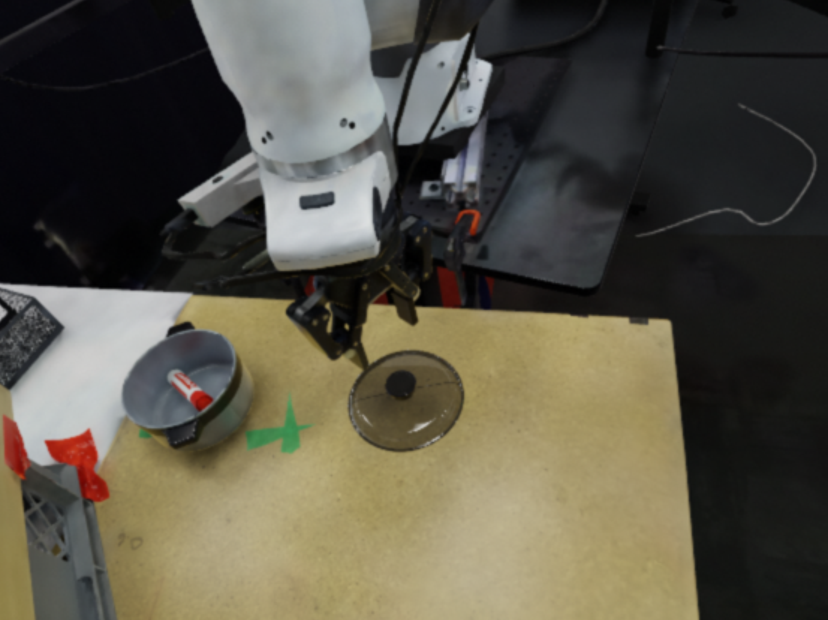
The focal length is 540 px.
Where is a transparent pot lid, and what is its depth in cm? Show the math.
Location: (419, 381)
Edges: (365, 441), (446, 361)
Size in pixels = sqrt((446 - 365)**2 + (441 - 361)**2) = 114 px
True size ~ 11.9 cm
Distance = focal length * true size / size in pixels = 540 * 11.9 / 114 = 56.4 cm
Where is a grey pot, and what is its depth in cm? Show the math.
Location: (205, 426)
Edges: (148, 432), (233, 347)
Size in pixels = sqrt((233 - 148)**2 + (432 - 347)**2) = 120 px
True size ~ 12.1 cm
Distance = focal length * true size / size in pixels = 540 * 12.1 / 120 = 54.5 cm
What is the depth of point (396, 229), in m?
0.381
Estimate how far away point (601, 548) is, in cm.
45.1
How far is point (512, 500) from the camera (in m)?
0.488
